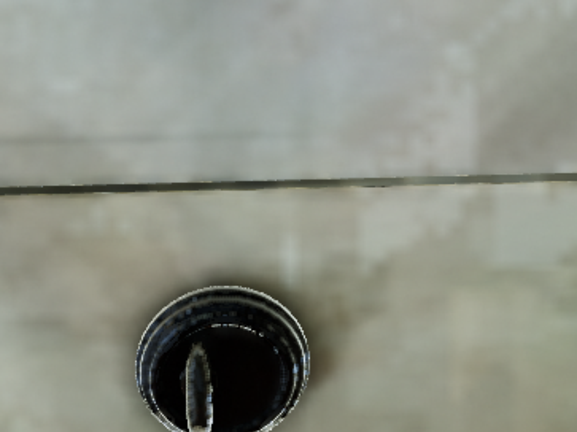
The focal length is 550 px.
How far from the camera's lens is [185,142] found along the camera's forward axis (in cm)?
18.0

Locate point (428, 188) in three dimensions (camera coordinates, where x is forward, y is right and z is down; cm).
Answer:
(20.0, 4.6, -1.0)

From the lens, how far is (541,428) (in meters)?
0.236

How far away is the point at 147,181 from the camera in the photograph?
0.181 m

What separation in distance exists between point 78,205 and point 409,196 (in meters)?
0.114

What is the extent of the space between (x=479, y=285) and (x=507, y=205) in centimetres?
3.0

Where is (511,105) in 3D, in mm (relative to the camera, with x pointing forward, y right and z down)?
(195, 71, -37)

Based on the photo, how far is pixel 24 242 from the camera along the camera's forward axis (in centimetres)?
18.1

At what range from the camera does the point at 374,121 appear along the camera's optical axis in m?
0.189

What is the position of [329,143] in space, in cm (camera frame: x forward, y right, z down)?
(18.9, 1.2, -2.5)

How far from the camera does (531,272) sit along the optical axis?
0.216 metres

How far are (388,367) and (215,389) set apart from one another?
6.6cm

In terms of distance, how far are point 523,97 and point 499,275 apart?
6.3 cm

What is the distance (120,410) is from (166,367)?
0.033m

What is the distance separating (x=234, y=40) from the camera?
0.173 m

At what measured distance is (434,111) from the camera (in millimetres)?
192

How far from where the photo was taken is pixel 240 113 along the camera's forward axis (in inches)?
7.11
